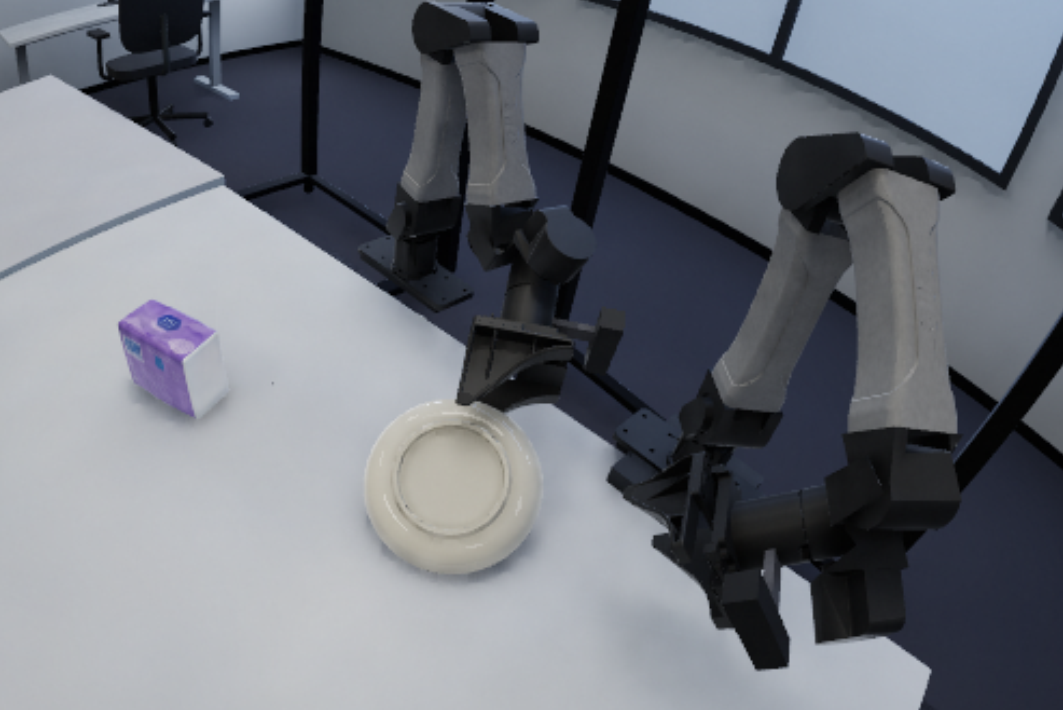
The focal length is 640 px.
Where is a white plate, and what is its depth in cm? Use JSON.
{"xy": [428, 478], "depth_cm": 61.1}
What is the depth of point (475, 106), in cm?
63.1
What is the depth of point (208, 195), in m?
1.06
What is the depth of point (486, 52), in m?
0.58
